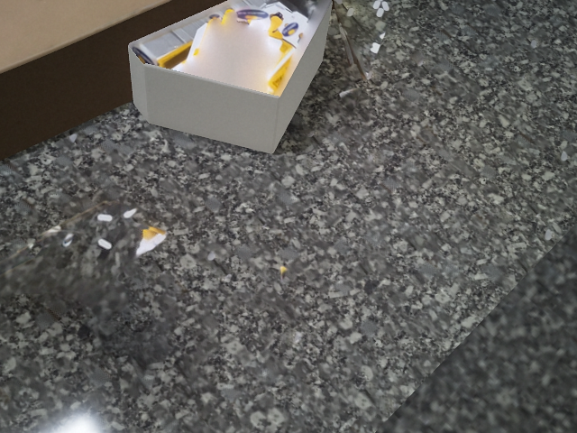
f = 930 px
Camera-to-point at (x=160, y=54) range? Report lengths in metres. About 1.42 m.
Work out how far the point at (x=189, y=102) is from the camera's viewpoint. Report lengths in metres. About 1.46 m.
How far is the point at (x=568, y=323) from where the picture was taken? Report lengths in metres. About 1.43 m.
How far does the camera sit from the point at (x=178, y=78)? Report lengths in metres. About 1.41 m.
How far from the camera would you say the point at (x=300, y=89) is? Report lengths in metres. About 1.54 m.
Along the viewing direction, how far away is the point at (x=515, y=320)? Report lengths in metres. About 1.42 m.
Length of the straight line joining the point at (x=160, y=54) and the point at (x=467, y=398)? Report lengths in metres. About 0.69 m.
